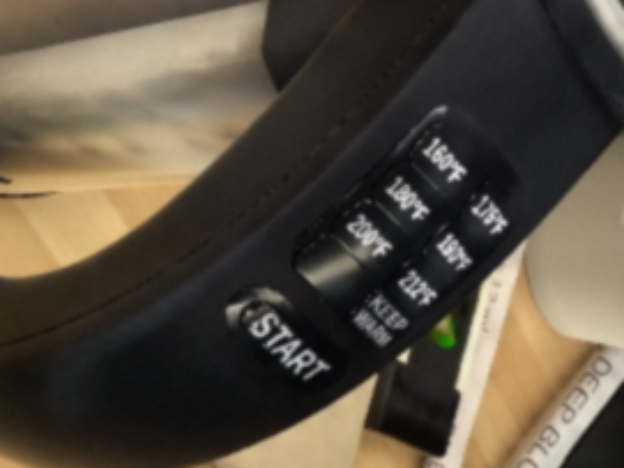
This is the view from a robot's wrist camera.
What is the Euclidean distance between the surface at (381,300) and the surface at (463,121)?
A: 4.2 centimeters
B: 2.9 centimeters
B
The surface at (118,224) — depth?
A: 7.8 centimeters
B: 41.6 centimeters
C: 13.6 centimeters
D: 23.8 centimeters
B
Give me the depth of the surface at (189,104).
A: 25.2 centimeters
B: 13.8 centimeters
C: 7.6 centimeters
A
i need the depth for the surface at (383,49)
A: 55.2 centimeters
B: 33.7 centimeters
C: 20.6 centimeters
D: 90.4 centimeters
C
If I'm looking through this camera, how far away is the surface at (574,153)?
A: 45.3 centimeters
B: 21.7 centimeters
C: 94.4 centimeters
B
Tell me how far into the scene the surface at (463,121) sits, measured from the camera.
A: 12.9 centimeters
B: 5.3 centimeters
C: 8.3 centimeters
D: 20.2 centimeters
D
how far is it the surface at (383,49) to the surface at (558,185)
A: 7.0 centimeters
B: 3.6 centimeters
B
